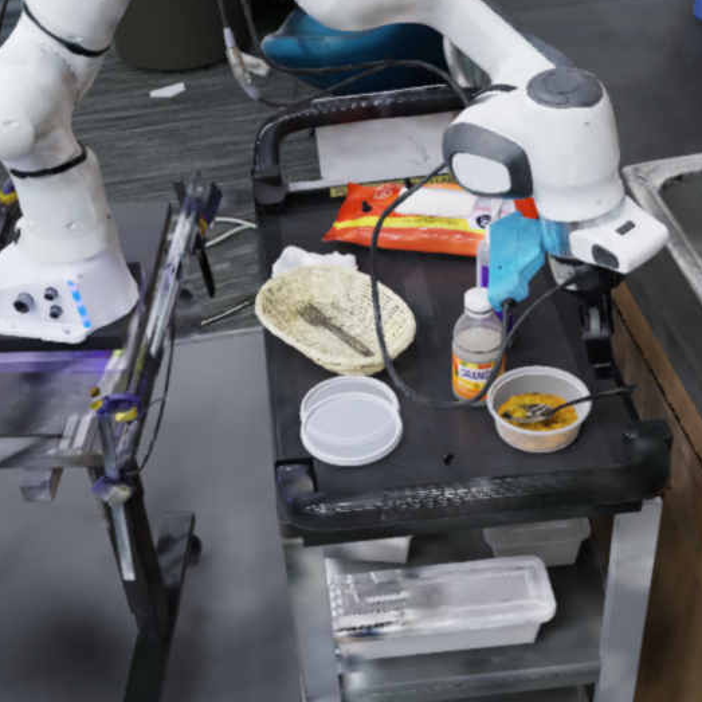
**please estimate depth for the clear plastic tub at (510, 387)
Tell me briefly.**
About 4.9 feet from the camera.

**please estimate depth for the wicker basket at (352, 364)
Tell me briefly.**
About 4.9 feet from the camera.

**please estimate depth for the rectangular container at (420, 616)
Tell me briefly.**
About 5.1 feet from the camera.

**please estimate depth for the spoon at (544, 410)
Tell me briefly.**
About 4.8 feet from the camera.

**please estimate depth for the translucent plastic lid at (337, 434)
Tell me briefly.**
About 4.8 feet from the camera.

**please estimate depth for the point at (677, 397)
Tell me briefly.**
About 5.2 feet from the camera.

